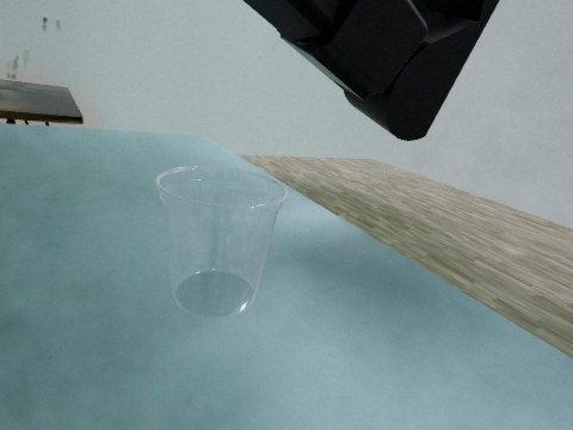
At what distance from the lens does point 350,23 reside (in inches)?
9.15

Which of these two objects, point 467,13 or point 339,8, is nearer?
point 339,8

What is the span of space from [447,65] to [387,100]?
2.55 inches

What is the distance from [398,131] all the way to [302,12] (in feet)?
0.511

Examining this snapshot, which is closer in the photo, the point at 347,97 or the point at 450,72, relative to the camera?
the point at 450,72

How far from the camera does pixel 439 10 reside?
30.8 centimetres

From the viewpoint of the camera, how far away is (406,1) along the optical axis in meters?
0.240

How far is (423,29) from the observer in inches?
10.23

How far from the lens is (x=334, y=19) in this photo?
0.239 metres

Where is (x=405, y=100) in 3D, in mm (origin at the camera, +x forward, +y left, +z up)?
(300, -115, 109)

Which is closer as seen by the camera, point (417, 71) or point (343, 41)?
point (343, 41)

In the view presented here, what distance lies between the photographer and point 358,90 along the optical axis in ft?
0.944

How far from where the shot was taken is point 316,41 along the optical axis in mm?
250

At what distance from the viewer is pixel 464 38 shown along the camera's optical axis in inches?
11.11

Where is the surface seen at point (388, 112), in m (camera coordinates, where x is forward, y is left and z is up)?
(0.302, -0.099, 0.098)

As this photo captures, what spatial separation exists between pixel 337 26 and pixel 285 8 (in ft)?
0.133

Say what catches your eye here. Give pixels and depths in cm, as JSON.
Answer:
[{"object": "clear plastic cup", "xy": [229, 210], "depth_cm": 14.5}]

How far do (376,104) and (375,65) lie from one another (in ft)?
0.174
